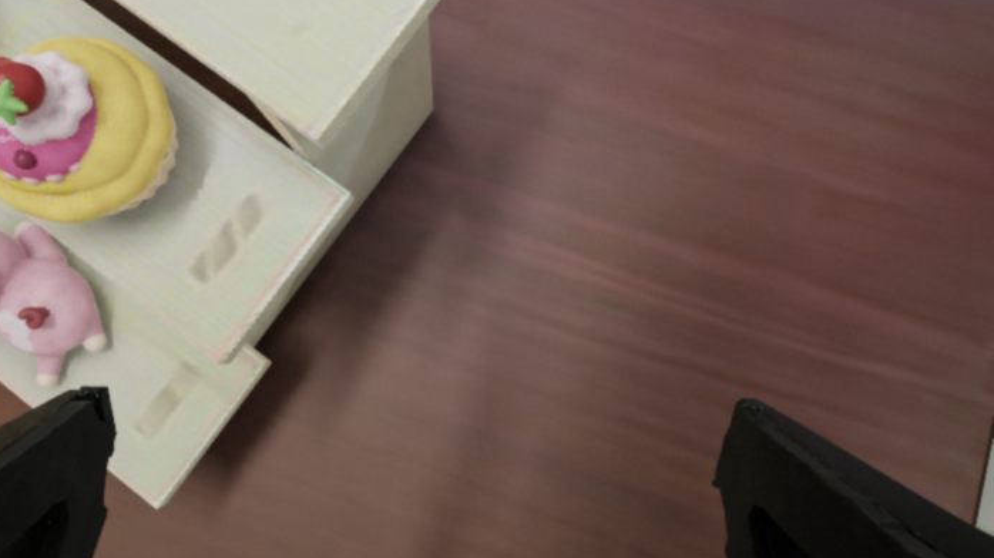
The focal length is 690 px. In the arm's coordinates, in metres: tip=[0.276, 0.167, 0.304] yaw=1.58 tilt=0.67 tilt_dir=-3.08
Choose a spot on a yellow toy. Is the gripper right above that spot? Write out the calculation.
Yellow toy: at (79, 107)
Going straight down, the gripper lands at: (440, 360)
Error right in the picture ~ -0.090 m
Error up in the picture ~ 0.066 m
Picture right, in the arm's axes = (cos(yaw), sin(yaw)) = (cos(1.58), sin(1.58)) = (-0.009, 1.000)
Picture up, in the arm's axes = (-sin(yaw), cos(yaw)) = (-1.000, -0.009)
Move = error right * picture right + error up * picture up = -0.090 * (-0.009, 1.000) + 0.066 * (-1.000, -0.009) = (-0.065, -0.091) m
Target = tip + move = (0.276, 0.167) + (-0.065, -0.091) = (0.211, 0.076) m
Distance to move = sqrt((-0.065)**2 + (-0.091)**2) = 0.112 m
Lined up (within 0.02 m)? 0.112 >= 0.02, so no
